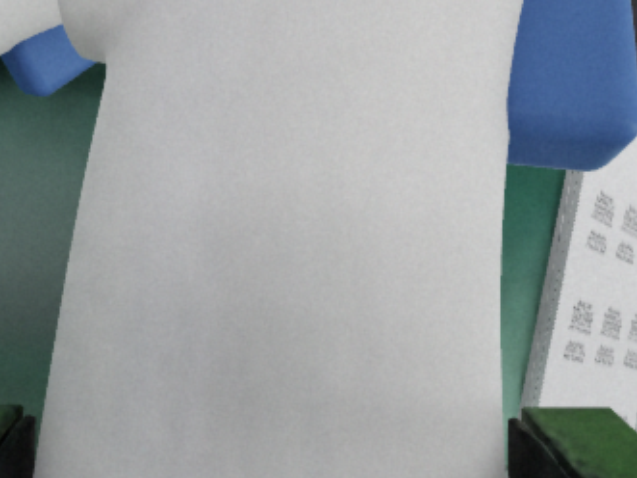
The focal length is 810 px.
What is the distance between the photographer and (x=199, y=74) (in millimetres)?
65

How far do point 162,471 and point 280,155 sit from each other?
2.4cm

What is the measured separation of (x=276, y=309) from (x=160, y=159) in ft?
0.050

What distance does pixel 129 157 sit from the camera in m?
0.064

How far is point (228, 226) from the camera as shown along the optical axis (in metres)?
0.060

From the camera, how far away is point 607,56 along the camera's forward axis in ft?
0.245

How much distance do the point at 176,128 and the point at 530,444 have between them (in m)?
0.036

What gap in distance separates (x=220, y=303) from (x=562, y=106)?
0.119ft

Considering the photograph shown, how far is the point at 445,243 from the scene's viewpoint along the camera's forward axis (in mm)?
64

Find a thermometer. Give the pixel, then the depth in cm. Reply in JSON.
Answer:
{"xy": [306, 403], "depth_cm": 5.7}

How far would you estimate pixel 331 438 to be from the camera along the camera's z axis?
0.185ft

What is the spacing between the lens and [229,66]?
0.211 feet

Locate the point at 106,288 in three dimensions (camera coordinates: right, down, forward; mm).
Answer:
(-16, 4, 61)

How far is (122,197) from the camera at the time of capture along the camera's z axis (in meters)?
0.063

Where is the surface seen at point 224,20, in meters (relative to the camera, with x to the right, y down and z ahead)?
(-0.008, -0.018, 0.066)
